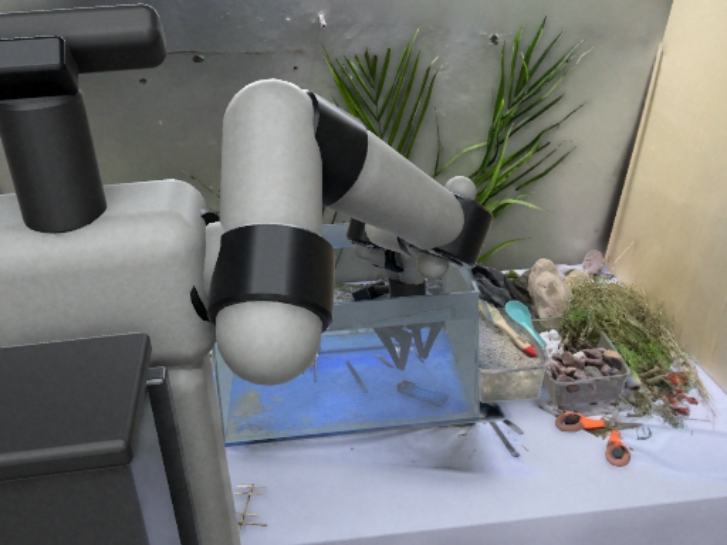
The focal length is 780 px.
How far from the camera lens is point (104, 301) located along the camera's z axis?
0.58m

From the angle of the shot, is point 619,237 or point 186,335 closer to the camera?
point 186,335

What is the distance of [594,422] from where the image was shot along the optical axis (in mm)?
1188

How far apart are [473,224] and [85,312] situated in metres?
0.41

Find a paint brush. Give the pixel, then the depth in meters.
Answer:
(499,320), 1.325 meters

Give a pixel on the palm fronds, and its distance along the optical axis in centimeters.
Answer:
[341, 87], 136.9 centimeters

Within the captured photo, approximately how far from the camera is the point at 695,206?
133.2 centimetres

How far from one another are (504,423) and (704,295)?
41.6 cm

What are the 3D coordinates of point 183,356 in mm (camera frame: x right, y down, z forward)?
(-140, 66, 610)

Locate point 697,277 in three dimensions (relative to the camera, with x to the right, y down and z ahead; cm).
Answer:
(56.7, 0.8, 132.5)

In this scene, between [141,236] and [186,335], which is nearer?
[141,236]

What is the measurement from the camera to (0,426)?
478 millimetres

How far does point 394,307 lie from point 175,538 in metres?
0.55

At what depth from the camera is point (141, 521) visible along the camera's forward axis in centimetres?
49.8

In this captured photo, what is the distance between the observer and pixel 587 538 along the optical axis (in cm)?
106.1

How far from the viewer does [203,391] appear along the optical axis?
2.075ft

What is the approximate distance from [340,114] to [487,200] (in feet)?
3.01

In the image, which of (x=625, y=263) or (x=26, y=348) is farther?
(x=625, y=263)

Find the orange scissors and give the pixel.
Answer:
(616, 439)

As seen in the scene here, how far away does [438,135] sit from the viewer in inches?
58.08
